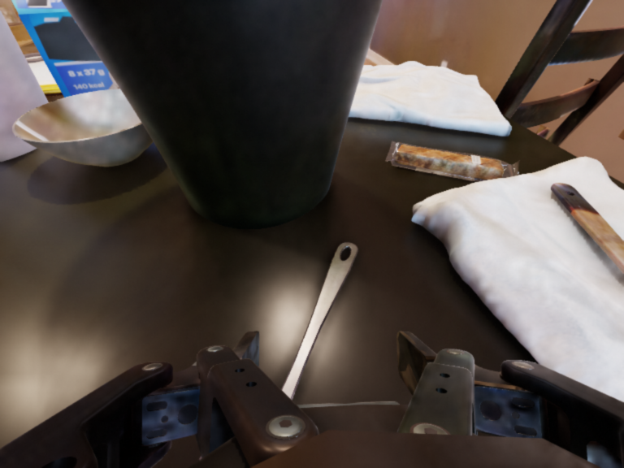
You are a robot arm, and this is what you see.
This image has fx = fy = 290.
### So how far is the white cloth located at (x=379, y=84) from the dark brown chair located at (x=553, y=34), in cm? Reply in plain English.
Just about 27.9 cm.

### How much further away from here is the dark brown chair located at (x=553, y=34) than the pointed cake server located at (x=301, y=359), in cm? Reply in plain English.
By about 27.1 cm.

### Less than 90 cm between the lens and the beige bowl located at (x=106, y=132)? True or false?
True.

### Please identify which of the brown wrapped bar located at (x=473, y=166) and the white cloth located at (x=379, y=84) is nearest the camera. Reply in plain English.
The brown wrapped bar, I think.

